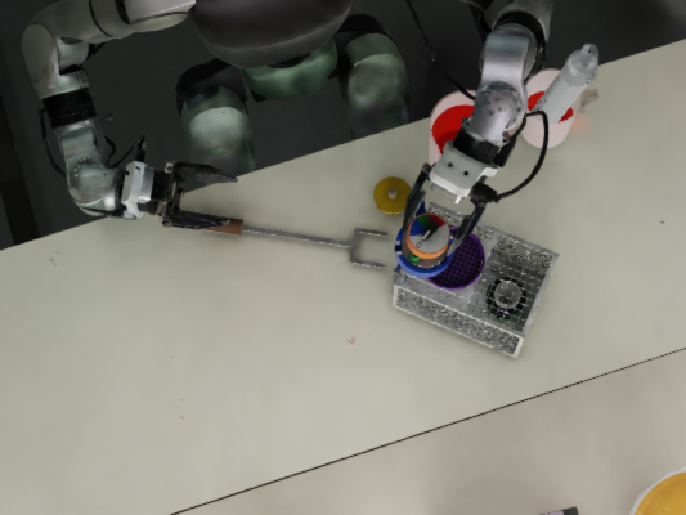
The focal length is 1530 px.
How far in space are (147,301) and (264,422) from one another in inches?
8.61

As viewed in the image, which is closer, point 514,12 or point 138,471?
point 514,12

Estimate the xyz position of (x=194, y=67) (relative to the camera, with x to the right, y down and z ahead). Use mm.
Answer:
(-211, -271, 2186)

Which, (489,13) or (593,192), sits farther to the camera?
(593,192)

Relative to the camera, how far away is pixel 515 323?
1.84 meters

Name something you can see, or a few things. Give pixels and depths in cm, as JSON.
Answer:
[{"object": "round yellow lid", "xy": [389, 200], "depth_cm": 196.1}, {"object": "cage", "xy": [426, 299], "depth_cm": 194.5}, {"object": "round orange dial", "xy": [435, 238], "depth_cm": 176.5}, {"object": "clear syringe", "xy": [570, 77], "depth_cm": 187.6}, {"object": "fork", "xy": [238, 224], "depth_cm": 196.7}, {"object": "blue collar", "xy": [422, 273], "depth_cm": 180.9}]

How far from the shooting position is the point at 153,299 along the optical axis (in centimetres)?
196.0

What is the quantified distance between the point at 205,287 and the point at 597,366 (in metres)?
0.51

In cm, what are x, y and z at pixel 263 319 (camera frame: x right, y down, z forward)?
(-10.2, 7.9, 195.0)

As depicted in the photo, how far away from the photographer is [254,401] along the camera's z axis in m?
1.92

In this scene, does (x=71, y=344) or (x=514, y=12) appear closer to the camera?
(x=514, y=12)

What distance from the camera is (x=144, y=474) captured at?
1892mm

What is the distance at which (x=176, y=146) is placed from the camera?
9.395 feet

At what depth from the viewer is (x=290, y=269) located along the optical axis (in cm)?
197.0

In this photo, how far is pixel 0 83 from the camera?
290.6 cm

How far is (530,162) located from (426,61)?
3.077ft

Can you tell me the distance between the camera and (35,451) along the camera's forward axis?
1903 mm

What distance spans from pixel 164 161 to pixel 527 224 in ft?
3.44
